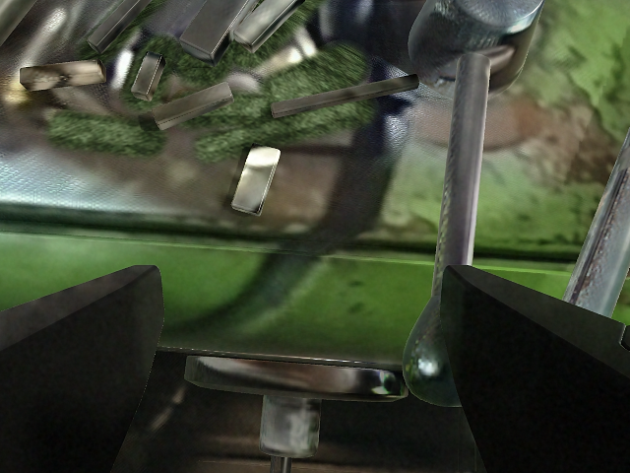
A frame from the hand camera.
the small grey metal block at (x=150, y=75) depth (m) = 0.27
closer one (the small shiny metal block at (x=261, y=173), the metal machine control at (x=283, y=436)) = small shiny metal block
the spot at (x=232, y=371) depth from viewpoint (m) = 0.34
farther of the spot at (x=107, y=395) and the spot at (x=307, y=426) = spot at (x=307, y=426)
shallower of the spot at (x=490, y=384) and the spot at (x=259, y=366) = spot at (x=490, y=384)
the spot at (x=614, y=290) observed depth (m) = 0.23
